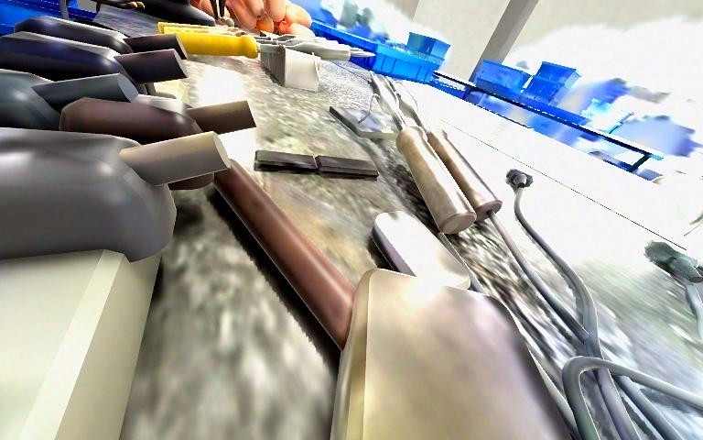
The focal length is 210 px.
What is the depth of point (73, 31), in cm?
9.8
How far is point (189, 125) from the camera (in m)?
0.084
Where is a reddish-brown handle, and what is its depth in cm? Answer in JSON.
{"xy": [267, 215], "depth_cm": 10.3}
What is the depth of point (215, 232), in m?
0.111
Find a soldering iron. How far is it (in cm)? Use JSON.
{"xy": [216, 47], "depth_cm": 33.1}
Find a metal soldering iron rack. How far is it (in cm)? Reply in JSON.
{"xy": [302, 72], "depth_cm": 35.8}
